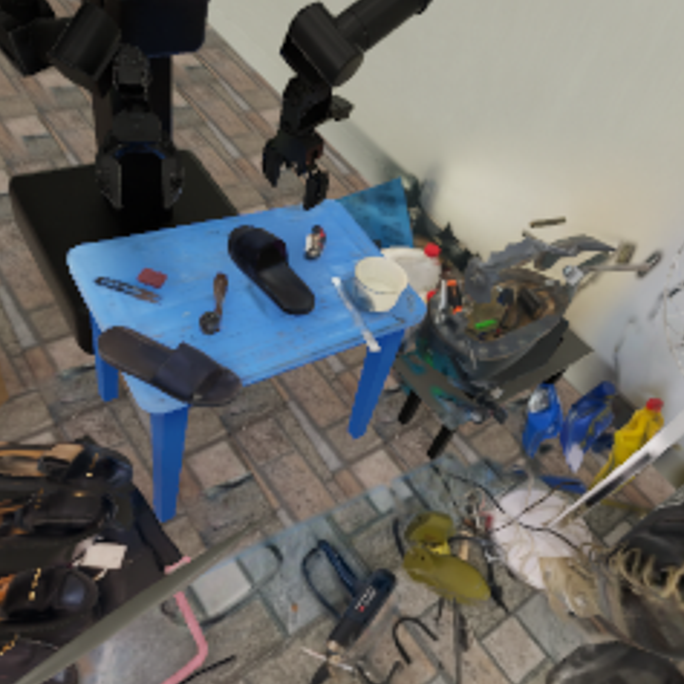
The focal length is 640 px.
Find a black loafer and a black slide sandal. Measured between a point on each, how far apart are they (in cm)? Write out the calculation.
Black loafer: pixel (59, 460), depth ≈ 115.7 cm
Black slide sandal: pixel (186, 370), depth ≈ 114.5 cm
Gap in the image plane ≈ 28.3 cm
Depth gap = 115.7 - 114.5 = 1.2 cm
Straight-line distance = √(gap in the image plane² + depth gap²) = √(28.3² + 1.2²) = 28.3 cm
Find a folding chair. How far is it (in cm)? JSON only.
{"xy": [142, 581], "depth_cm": 115.7}
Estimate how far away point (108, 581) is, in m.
1.14
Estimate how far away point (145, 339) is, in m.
1.22
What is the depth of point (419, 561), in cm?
160.3
